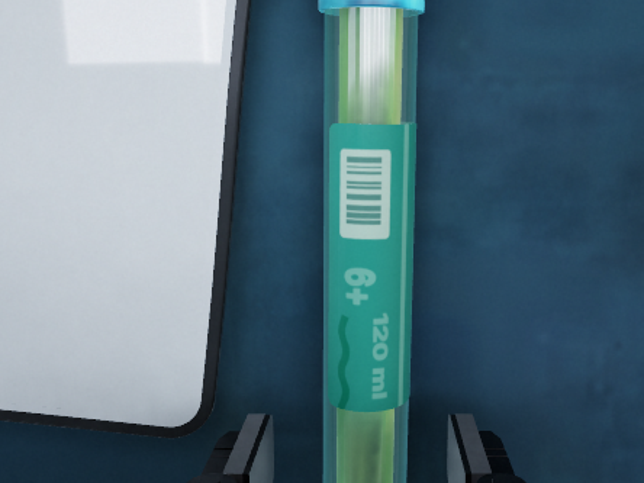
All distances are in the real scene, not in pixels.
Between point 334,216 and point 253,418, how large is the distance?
0.062m

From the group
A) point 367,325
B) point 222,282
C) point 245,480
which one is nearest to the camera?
point 245,480

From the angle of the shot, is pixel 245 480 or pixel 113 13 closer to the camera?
pixel 245 480

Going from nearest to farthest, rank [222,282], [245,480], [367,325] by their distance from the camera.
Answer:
[245,480]
[367,325]
[222,282]

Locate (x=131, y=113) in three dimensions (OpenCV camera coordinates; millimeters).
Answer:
(-56, -38, 221)

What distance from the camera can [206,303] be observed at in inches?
9.11

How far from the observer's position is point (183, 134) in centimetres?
22.1

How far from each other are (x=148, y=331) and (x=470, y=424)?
0.339 ft

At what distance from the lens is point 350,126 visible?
7.68 inches

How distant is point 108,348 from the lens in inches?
9.32

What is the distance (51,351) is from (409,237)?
12.0cm

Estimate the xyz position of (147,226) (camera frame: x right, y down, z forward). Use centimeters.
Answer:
(-5.3, -0.5, 22.8)

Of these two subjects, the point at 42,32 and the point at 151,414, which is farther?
the point at 151,414

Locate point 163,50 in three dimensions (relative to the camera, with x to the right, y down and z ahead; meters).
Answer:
(-0.046, -0.056, 0.217)

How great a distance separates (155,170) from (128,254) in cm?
2.8

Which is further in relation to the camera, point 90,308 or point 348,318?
point 90,308

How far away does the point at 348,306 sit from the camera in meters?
0.205

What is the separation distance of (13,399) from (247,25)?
0.140 metres

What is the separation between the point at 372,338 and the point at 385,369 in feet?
0.033

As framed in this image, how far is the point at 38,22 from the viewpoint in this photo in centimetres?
21.8

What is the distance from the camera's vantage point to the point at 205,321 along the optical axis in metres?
0.232

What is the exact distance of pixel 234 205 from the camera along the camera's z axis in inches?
8.97

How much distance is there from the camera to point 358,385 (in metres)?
0.209
